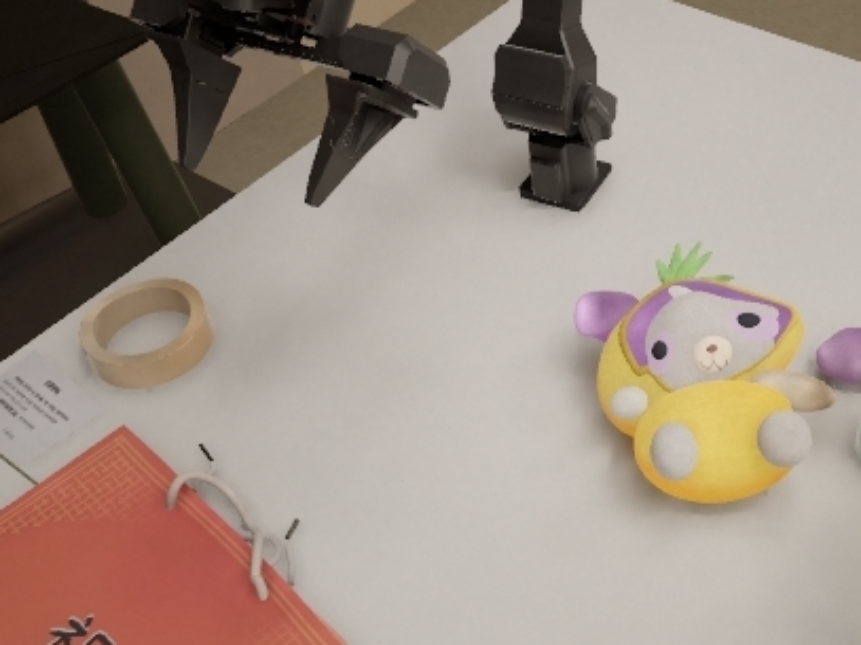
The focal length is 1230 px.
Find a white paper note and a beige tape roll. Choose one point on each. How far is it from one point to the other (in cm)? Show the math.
White paper note: at (41, 394), depth: about 97.8 cm
Beige tape roll: at (178, 358), depth: about 97.0 cm
Difference across the image: about 11.5 cm
Depth difference = 97.8 - 97.0 = 0.8 cm
Total distance = sqrt(difference across the image^2 + depth difference^2) = sqrt(11.5^2 + 0.8^2) = 11.5 cm
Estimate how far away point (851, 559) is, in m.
0.82
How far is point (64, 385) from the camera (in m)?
0.98
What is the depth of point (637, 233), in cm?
106.0
